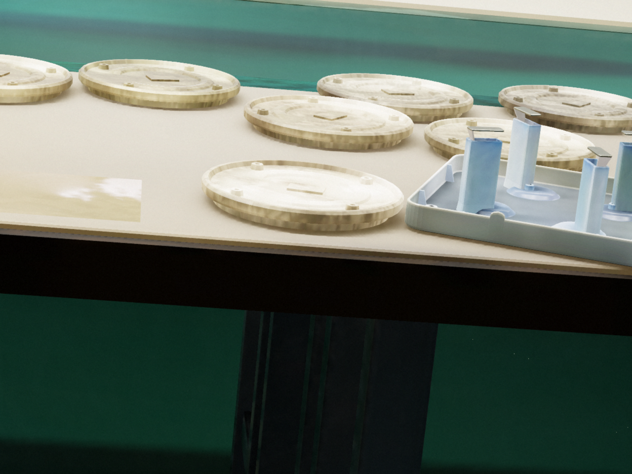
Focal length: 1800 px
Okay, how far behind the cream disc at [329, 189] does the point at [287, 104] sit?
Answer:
about 0.21 meters
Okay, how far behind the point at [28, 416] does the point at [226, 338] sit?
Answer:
about 0.42 meters
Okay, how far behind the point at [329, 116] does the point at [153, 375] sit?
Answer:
about 1.64 meters
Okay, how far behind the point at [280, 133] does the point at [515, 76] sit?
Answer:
about 0.35 meters
